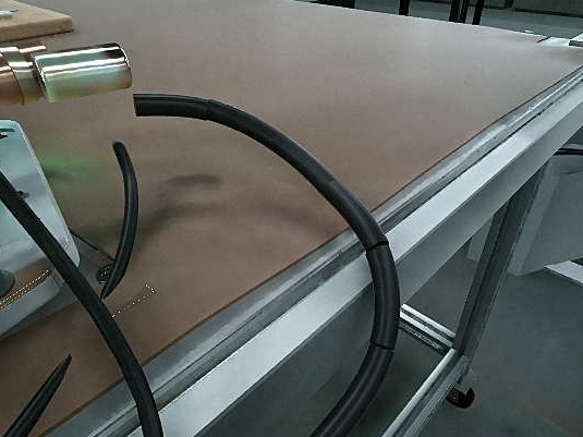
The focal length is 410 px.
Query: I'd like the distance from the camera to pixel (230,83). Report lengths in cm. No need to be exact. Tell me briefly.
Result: 39 cm, roughly.
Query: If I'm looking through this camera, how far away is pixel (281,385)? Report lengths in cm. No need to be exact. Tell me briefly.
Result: 15 cm, roughly.
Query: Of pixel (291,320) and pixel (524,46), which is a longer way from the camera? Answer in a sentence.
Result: Pixel (524,46), it's more distant.
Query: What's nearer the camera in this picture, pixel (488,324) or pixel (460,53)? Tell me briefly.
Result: Pixel (460,53), by the look of it.
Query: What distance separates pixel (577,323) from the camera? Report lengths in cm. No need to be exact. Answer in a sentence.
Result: It's 106 cm away.
